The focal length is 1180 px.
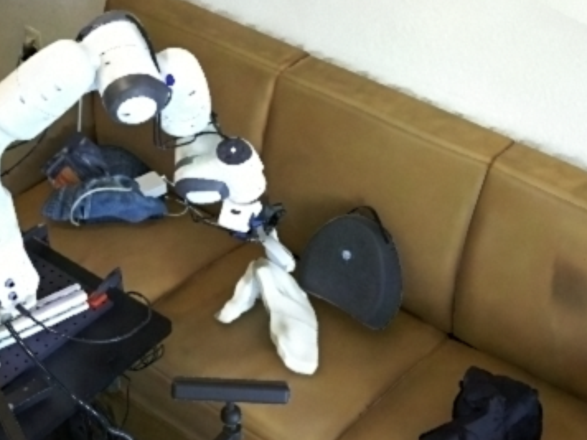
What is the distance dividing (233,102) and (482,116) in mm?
635

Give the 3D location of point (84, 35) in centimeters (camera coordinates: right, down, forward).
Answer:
(-36.4, -32.3, 205.6)

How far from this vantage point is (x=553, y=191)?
2.460m

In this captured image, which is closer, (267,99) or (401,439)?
(401,439)

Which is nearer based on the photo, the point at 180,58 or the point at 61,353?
the point at 180,58

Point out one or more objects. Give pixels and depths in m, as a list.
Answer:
- dark grey case (350, 269): 2.685 m
- white adapter (152, 187): 3.012 m
- off-white cloth (294, 341): 2.617 m
- dark navy clothing (500, 421): 2.325 m
- blue jeans (88, 167): 3.054 m

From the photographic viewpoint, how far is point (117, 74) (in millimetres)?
1995

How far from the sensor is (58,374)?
2.258 m

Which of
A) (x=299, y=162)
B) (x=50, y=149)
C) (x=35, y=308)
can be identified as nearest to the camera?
(x=35, y=308)

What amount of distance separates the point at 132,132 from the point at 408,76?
2.705ft

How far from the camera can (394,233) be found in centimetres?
270.8

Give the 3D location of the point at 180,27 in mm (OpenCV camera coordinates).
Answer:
(-287, -491, 2990)

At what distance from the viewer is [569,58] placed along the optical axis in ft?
7.932

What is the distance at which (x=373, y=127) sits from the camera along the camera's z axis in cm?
268.6

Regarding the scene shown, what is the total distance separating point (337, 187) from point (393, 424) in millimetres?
581

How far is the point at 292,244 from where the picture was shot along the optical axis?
9.775 feet

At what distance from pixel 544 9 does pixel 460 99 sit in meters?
0.351

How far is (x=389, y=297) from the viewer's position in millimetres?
2668
